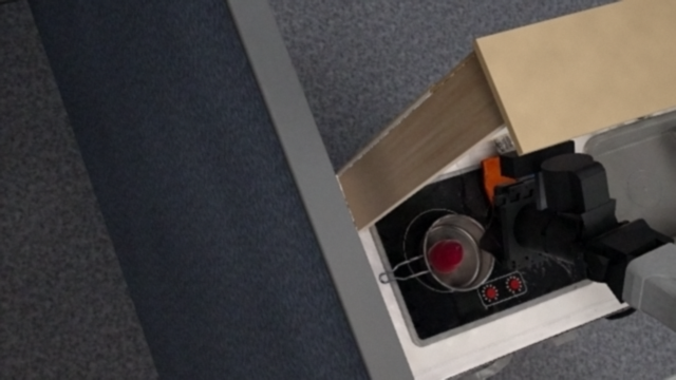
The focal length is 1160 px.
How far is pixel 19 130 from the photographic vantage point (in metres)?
1.98

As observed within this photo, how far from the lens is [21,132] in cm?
198.3

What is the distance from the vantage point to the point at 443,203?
4.841 feet

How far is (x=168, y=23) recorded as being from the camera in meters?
1.37

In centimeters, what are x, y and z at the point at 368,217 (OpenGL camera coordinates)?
(3.6, -3.4, -139.1)

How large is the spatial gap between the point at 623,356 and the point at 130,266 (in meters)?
0.98

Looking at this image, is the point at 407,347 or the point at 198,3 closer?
the point at 198,3

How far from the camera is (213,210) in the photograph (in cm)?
141.5

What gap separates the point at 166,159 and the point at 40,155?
525 millimetres

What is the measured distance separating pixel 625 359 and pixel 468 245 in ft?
2.97

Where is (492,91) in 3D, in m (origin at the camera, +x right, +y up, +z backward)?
(0.139, 0.089, -1.045)

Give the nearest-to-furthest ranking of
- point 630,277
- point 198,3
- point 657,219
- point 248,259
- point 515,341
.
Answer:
point 630,277 → point 198,3 → point 248,259 → point 515,341 → point 657,219

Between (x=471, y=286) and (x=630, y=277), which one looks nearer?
(x=630, y=277)

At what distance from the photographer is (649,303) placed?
1.18 metres

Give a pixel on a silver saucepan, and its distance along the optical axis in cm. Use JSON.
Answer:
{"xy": [469, 229], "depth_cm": 146.6}

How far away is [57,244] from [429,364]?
802 millimetres

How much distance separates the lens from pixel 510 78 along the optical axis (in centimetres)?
104.7

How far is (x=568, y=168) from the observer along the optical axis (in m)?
1.25
